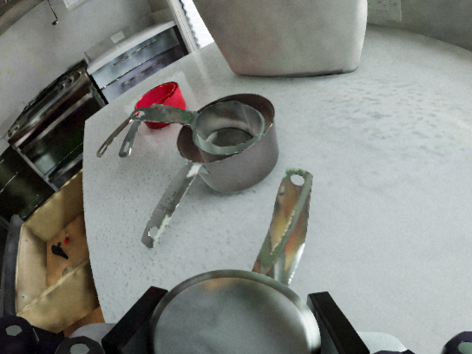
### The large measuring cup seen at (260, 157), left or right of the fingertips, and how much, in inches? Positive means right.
0.4

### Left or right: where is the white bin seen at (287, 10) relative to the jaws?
right

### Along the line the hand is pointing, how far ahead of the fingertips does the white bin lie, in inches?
5.1

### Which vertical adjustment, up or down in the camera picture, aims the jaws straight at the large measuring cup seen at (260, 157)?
up

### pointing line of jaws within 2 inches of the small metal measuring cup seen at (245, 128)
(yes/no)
No.

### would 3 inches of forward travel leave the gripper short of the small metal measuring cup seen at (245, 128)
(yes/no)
Yes.

